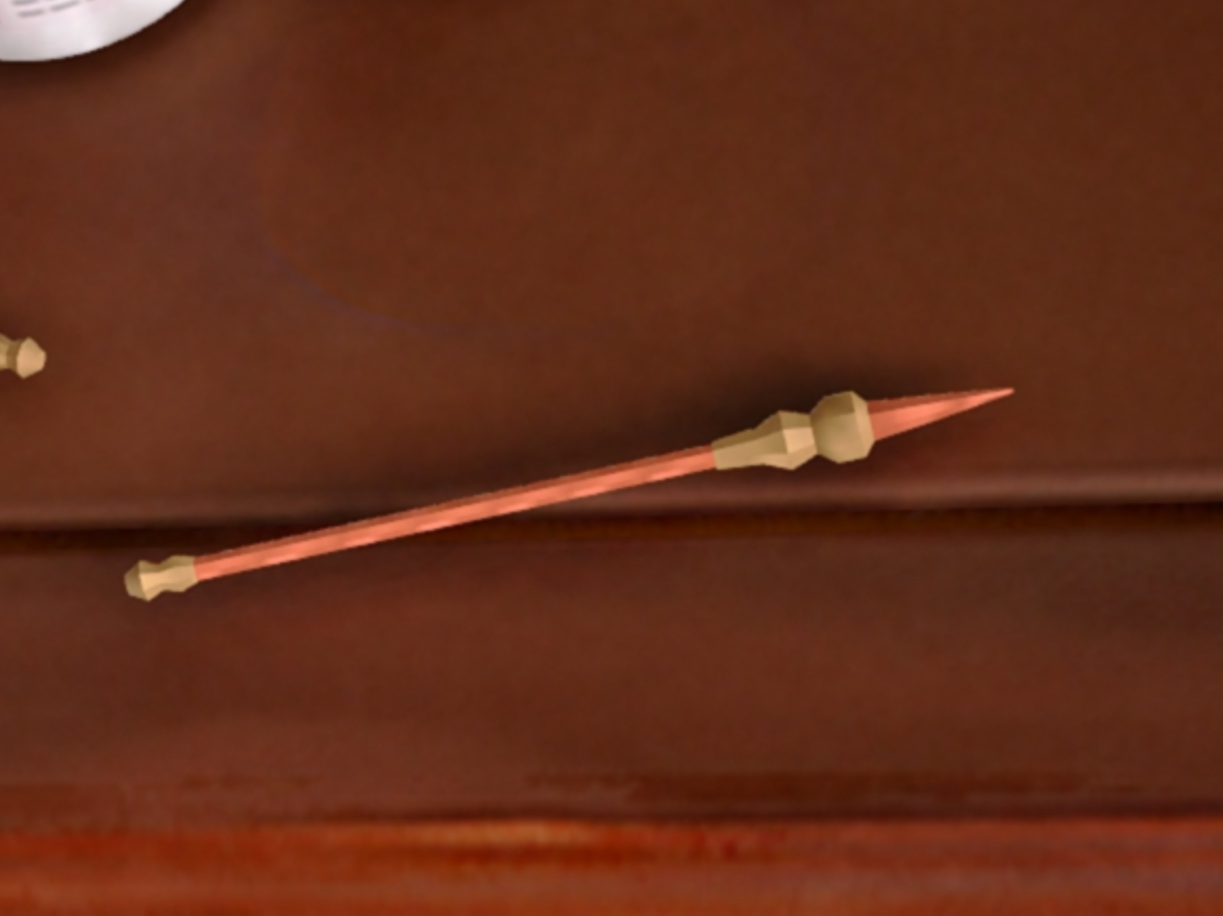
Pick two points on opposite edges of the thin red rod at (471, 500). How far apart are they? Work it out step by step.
Physical size ≈ 10.1 cm
Endpoints: (130, 569), (1012, 393)
Size in pixels = √((1012 - 130)² + (569 - 393)²) = 899 px
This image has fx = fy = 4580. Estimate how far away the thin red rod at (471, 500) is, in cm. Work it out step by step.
Distance = focal length · physical size / size in pixels = 4580 · 10.1 / 899 = 51.5 cm
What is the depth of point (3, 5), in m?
0.560
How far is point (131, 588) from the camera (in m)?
0.525
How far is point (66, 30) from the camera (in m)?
0.565
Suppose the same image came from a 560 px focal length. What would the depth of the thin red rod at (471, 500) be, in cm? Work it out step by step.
Distance = focal length · physical size / size in pixels = 560 · 10.1 / 899 = 6.3 cm
